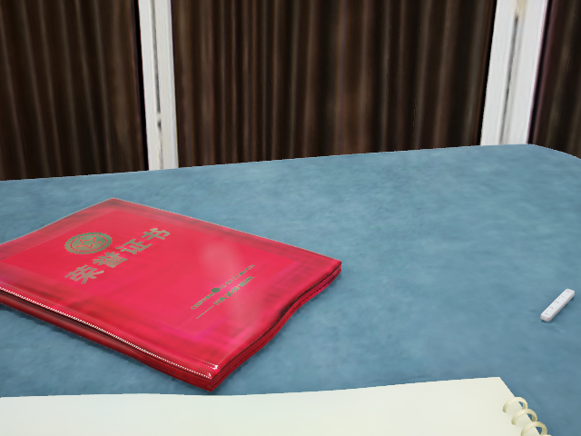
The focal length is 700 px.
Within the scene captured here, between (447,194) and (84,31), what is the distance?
1.913 ft

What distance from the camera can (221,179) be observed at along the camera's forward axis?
65.7 centimetres

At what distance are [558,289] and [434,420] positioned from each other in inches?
7.06

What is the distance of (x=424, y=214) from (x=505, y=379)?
0.733ft

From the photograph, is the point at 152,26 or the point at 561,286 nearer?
the point at 561,286

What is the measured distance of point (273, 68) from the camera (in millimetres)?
917

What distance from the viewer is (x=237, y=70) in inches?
37.26

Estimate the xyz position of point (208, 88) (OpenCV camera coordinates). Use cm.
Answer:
(-11.5, -18.2, 98.3)

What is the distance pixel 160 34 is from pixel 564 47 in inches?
21.36

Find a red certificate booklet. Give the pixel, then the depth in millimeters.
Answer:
(173, 273), 461 millimeters

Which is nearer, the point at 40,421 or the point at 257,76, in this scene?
the point at 40,421

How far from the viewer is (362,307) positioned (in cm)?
44.9

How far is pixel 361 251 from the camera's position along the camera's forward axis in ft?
1.715

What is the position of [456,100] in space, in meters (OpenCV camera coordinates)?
(0.192, -0.136, 0.812)

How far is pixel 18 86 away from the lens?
3.063 feet

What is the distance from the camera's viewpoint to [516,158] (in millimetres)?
721

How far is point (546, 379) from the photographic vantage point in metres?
0.382

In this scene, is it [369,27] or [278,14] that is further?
[278,14]

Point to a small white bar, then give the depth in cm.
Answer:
(554, 307), 44.3 cm
